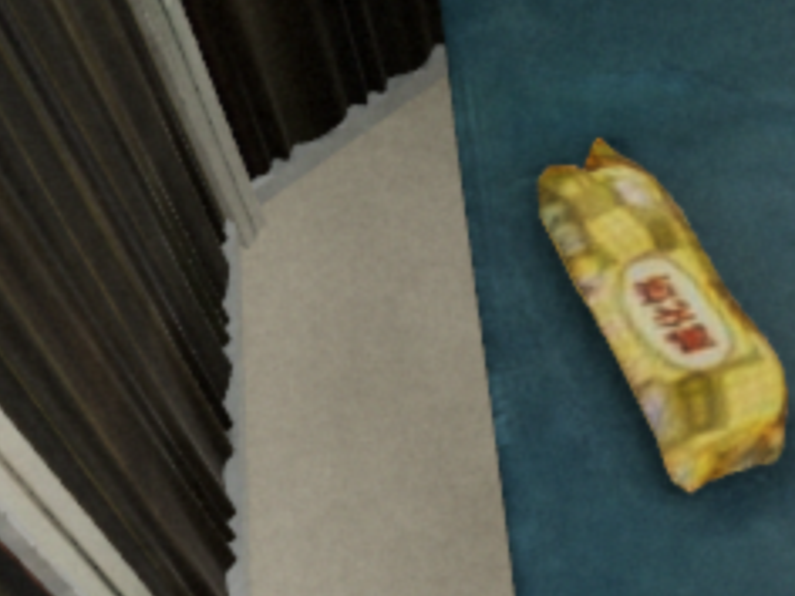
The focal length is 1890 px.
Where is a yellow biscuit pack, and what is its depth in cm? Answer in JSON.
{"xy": [621, 213], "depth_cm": 102.8}
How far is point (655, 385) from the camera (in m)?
0.98
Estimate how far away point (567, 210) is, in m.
1.04
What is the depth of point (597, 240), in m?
1.02
